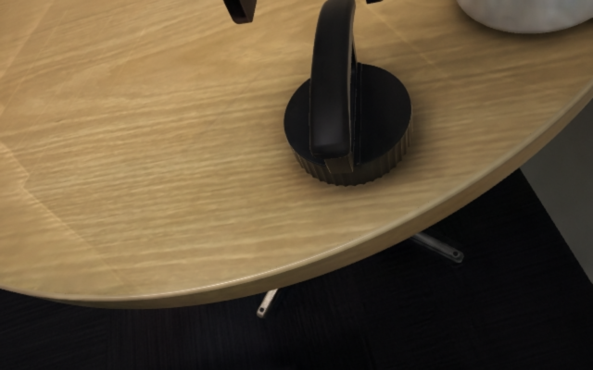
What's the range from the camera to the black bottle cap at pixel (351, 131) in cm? 19.8
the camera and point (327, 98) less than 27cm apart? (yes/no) Yes
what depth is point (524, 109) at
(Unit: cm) 20.6
